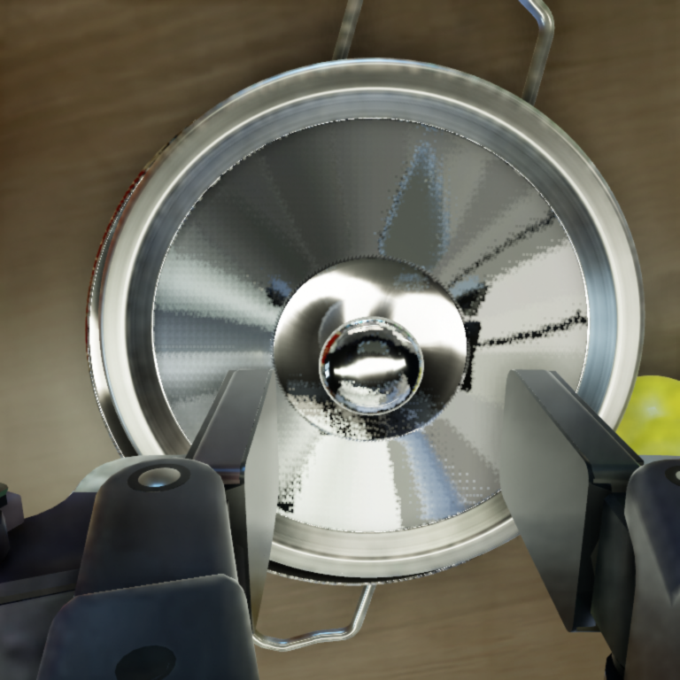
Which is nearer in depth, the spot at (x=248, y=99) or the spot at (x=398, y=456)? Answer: the spot at (x=248, y=99)
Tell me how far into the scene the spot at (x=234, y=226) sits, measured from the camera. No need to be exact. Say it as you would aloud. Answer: twelve centimetres
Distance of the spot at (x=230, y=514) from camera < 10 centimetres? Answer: yes
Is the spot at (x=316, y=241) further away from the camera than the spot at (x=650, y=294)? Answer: no
